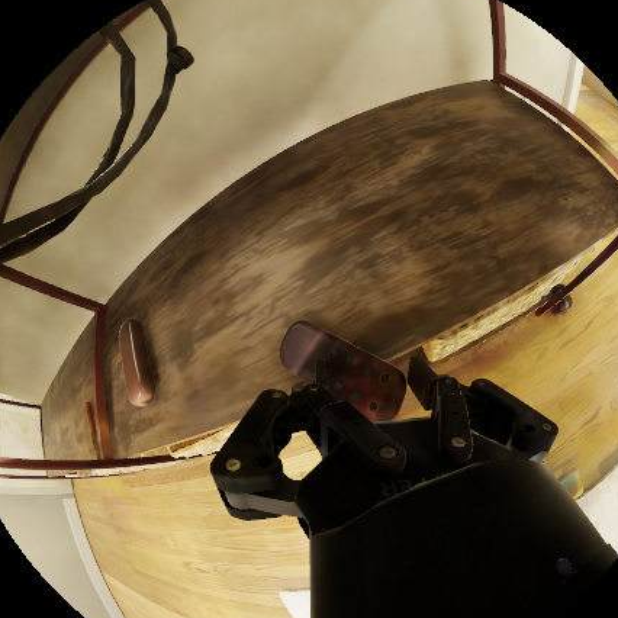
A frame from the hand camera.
**Question:** Find the distance between the spot at pixel (x=244, y=51) and the camera. Give it in cm. Leave out the unit.
**Answer:** 19.9

**Question:** The glasses case seen at (x=134, y=350) — depth in cm? Leave out the unit.
**Answer:** 29.3

**Question:** Taking 80 centimetres as the threshold, is the spot at pixel (x=215, y=208) beyond it from the camera? Write 1 for yes and 0 for no.
**Answer:** 0

